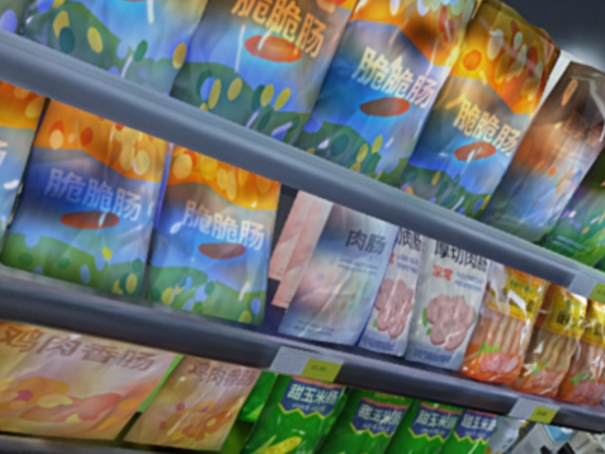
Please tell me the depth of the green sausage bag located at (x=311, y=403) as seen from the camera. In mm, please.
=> 835 millimeters
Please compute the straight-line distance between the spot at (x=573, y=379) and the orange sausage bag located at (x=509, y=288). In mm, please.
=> 216 millimeters
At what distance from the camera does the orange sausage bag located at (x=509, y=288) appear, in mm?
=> 870 millimeters
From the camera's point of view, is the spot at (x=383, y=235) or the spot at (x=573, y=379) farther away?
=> the spot at (x=573, y=379)
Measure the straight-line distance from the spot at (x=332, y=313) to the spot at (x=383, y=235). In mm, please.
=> 116 millimeters
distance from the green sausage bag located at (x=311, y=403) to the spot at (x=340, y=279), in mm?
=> 213 millimeters
